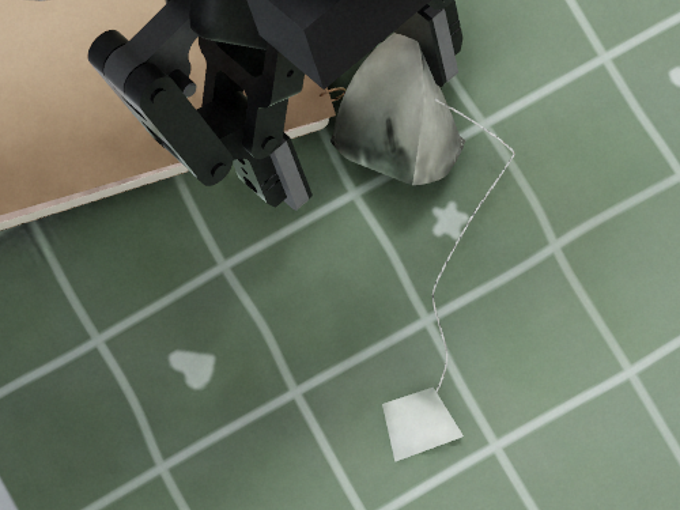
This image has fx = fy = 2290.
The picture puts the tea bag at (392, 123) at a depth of 72.9 centimeters.
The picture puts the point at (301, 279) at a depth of 74.2 centimeters.
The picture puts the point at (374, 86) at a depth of 73.6 centimeters.
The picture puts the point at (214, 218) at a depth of 74.9 centimeters.
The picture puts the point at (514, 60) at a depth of 76.0 centimeters.
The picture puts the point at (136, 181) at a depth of 74.5 centimeters.
